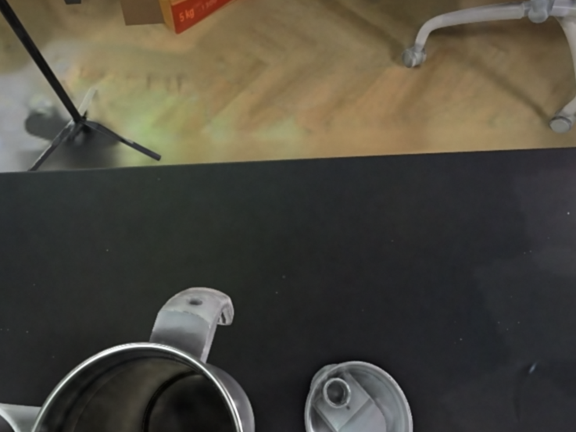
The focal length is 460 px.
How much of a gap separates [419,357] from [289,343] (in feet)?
0.38

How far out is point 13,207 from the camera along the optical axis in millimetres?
440

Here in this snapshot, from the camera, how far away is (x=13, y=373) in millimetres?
384

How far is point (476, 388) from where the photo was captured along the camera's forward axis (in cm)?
41.5

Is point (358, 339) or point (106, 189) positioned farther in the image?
point (106, 189)

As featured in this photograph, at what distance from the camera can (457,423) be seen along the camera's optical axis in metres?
0.40

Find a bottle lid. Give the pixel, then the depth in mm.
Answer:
[354, 418], 387 mm

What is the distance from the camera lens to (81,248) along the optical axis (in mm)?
430

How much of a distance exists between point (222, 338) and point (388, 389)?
0.15 meters

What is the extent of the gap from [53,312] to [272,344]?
203 millimetres

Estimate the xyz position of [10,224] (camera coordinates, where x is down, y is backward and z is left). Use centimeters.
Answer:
(0.9, -43.3, 27.9)

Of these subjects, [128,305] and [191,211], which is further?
[191,211]

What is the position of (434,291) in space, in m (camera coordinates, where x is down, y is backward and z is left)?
(0.071, -0.444, -0.135)

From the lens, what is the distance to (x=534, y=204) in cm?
48.7

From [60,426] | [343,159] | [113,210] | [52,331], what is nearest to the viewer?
[60,426]

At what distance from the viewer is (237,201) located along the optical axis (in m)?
0.46

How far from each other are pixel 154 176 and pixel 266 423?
0.26m

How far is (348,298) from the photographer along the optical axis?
0.43 metres
